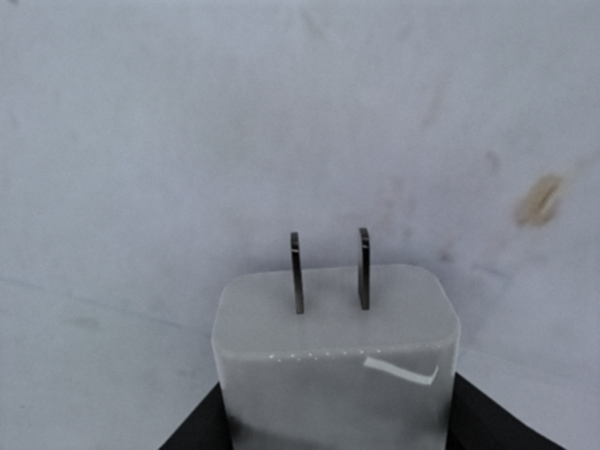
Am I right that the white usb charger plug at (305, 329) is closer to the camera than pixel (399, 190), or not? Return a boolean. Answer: true
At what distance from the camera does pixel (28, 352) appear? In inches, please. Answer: around 5.4 inches
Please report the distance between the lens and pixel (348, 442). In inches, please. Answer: around 3.4 inches
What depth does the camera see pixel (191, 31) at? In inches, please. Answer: around 3.8 inches
